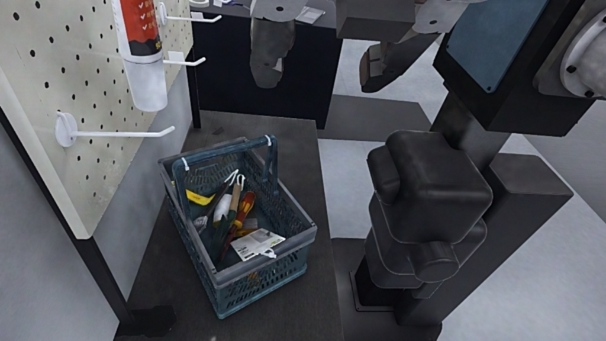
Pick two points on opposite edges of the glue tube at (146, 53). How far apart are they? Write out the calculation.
Actual size ≈ 3.3 cm
Endpoints: (122, 58), (162, 50)
Size in pixels = √((162 - 122)² + (58 - 50)²) = 41 px
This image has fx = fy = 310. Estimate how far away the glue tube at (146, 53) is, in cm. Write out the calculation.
Depth = focal length × actual size / size in pixels = 310 × 3.3 / 41 = 25.0 cm
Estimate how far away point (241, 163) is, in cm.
76.9
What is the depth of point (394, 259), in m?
0.798
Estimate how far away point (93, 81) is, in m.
0.354
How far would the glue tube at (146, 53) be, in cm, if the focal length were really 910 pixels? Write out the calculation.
Depth = focal length × actual size / size in pixels = 910 × 3.3 / 41 = 73.2 cm
